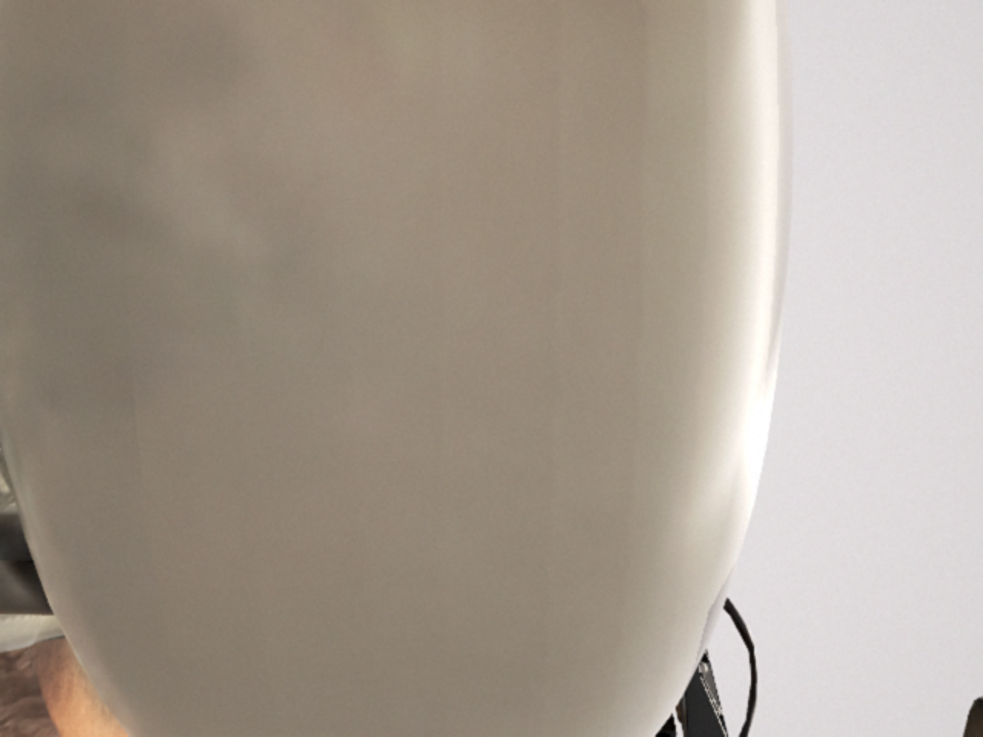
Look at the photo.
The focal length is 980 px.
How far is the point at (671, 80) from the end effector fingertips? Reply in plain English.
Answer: Close to 6.6 cm.
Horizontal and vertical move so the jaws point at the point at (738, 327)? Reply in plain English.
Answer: That's 2.5 cm to the right and 4.2 cm up.
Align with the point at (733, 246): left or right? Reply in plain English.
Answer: Confirmed: right.
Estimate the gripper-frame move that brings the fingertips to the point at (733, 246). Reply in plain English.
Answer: The fingertips will meet the point at (733, 246) after a gripper-frame move of 2.4 cm to the right, 4.9 cm up and 0.8 cm forward.
